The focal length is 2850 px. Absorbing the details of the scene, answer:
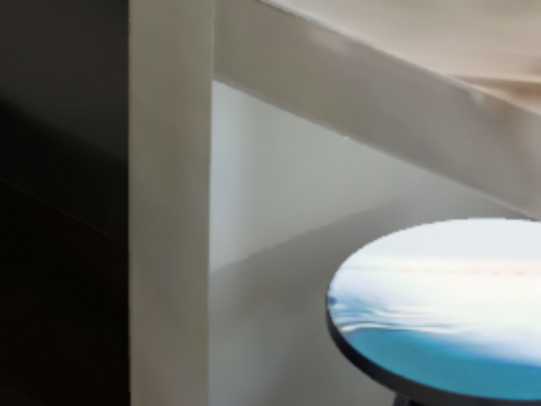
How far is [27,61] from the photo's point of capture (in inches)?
147.26

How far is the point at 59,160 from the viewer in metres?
3.567

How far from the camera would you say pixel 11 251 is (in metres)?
3.826

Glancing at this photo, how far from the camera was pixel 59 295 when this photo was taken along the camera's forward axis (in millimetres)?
3783

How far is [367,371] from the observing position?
3.178 meters

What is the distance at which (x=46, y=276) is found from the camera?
378.9cm
